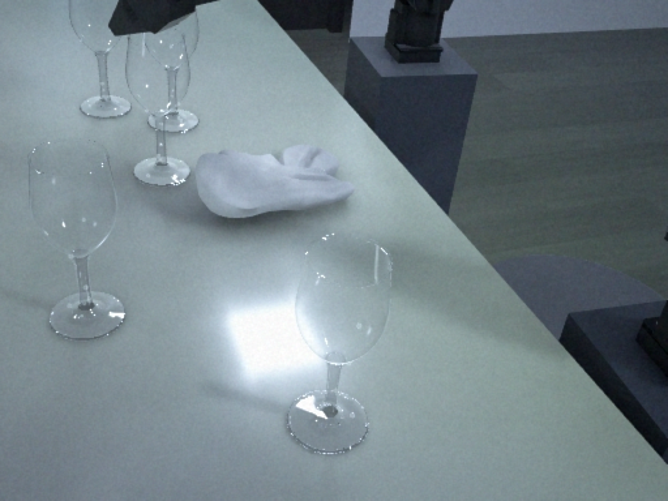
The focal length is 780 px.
Comparing point (x=18, y=111) with the clear wine glass at (x=159, y=58), the nearer to the camera is the clear wine glass at (x=159, y=58).
Seen from the camera, the white cloth at (x=305, y=170) lies at a depth of 29.7 inches.
The distance between the lens and point (x=437, y=56) is 42.2 inches.
Along the camera's viewing axis, point (x=15, y=18) is 41.6 inches out.
Between point (x=360, y=182) and point (x=326, y=94), the one closer to the camera is point (x=360, y=182).
Straight-line distance, the clear wine glass at (x=159, y=58) to the white cloth at (x=305, y=170): 6.8 inches.
In camera coordinates, point (x=347, y=73) has a depth of 45.3 inches.
